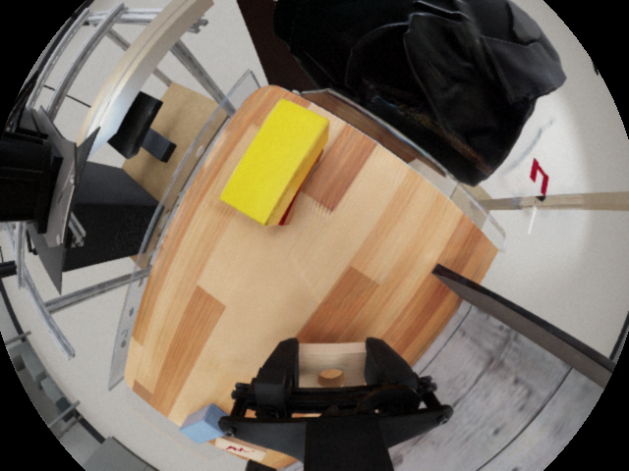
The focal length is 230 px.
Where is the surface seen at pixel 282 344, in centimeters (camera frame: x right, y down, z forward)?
(-1.9, 6.4, 12.1)

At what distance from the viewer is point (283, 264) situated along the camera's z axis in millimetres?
165

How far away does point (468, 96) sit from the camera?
0.586 feet

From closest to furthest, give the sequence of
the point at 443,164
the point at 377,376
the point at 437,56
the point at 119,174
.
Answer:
the point at 377,376, the point at 437,56, the point at 443,164, the point at 119,174

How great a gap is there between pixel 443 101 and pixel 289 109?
235 mm

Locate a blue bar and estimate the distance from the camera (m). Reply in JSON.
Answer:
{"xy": [205, 424], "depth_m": 0.150}

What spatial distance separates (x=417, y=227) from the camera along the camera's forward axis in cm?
16.1

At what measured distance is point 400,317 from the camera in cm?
16.7

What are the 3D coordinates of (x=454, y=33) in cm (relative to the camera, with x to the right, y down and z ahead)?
(16.0, -23.1, 14.8)

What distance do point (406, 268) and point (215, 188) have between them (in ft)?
0.524

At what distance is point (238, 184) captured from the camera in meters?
0.102

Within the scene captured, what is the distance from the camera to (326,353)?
0.394ft

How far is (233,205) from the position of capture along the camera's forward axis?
10.3 cm

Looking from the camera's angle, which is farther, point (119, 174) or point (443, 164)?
point (119, 174)

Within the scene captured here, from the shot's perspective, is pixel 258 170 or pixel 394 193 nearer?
pixel 258 170

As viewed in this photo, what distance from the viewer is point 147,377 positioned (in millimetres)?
179

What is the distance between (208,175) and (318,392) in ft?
0.540

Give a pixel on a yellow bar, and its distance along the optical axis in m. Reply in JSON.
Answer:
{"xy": [264, 158], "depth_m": 0.101}

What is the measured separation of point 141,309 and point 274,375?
0.177 metres
